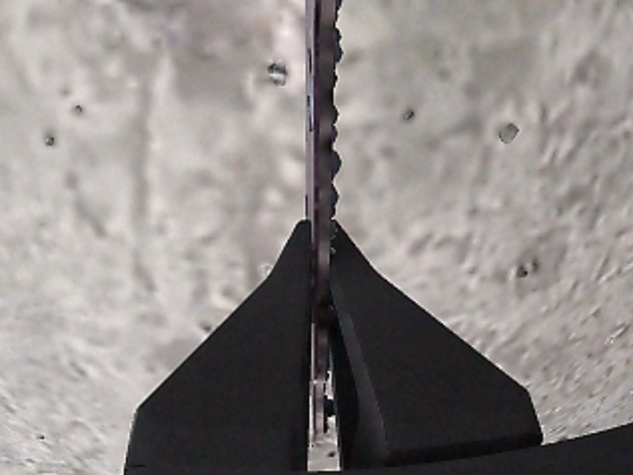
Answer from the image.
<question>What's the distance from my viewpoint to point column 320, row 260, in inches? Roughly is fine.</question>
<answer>approximately 4 inches</answer>
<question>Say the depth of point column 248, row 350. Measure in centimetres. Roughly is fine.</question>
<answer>approximately 6 centimetres</answer>
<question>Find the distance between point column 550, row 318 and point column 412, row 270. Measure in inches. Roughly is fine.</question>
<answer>approximately 8 inches</answer>
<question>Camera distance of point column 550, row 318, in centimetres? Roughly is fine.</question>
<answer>approximately 46 centimetres</answer>
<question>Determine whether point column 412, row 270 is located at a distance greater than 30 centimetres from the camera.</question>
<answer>yes</answer>
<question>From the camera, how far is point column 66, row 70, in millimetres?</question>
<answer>approximately 256 millimetres</answer>
